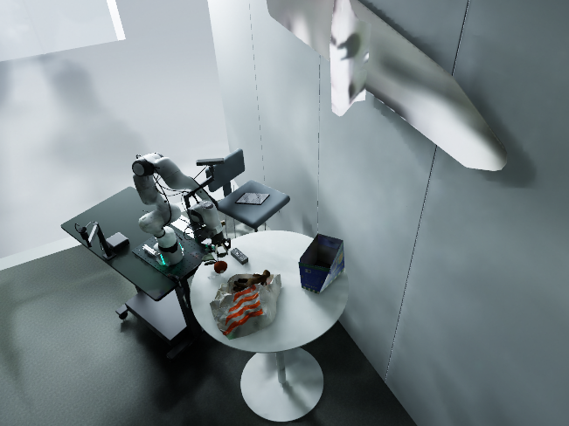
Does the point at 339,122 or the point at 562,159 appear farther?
the point at 339,122

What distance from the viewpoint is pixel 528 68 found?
4.444 ft

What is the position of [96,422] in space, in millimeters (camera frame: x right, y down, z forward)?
(-1309, 1459, 2949)

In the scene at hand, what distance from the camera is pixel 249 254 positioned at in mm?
2636

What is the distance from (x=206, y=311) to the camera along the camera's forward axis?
2.31 meters

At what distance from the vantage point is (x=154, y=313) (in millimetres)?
3398

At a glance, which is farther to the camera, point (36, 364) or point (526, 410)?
point (36, 364)

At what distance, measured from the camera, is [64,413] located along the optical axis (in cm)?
300.9

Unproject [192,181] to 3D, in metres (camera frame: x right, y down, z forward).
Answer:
(-0.521, -0.181, 2.443)

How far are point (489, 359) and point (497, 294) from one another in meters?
0.38

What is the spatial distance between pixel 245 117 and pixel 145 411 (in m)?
2.59

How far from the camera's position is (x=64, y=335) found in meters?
3.53

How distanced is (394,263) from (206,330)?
43.75 inches

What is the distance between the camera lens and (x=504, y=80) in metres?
1.44

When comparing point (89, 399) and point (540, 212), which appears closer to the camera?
point (540, 212)

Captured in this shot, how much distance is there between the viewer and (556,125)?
4.353ft

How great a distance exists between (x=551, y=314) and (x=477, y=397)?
79.6 cm
